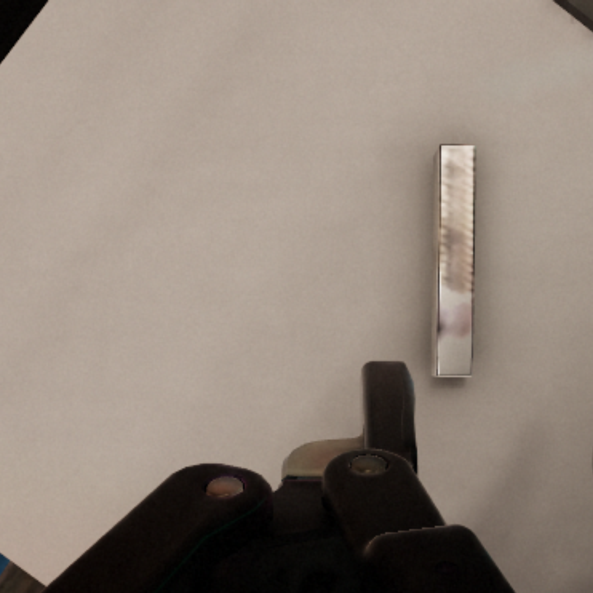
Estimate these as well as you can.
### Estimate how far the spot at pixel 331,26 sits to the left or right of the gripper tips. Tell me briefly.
Best guess: 3.0 centimetres left.

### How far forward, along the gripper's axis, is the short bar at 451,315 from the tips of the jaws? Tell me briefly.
6.8 centimetres forward.

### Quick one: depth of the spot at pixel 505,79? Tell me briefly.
24.7 centimetres or so.

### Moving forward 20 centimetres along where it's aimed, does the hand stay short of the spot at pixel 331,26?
no

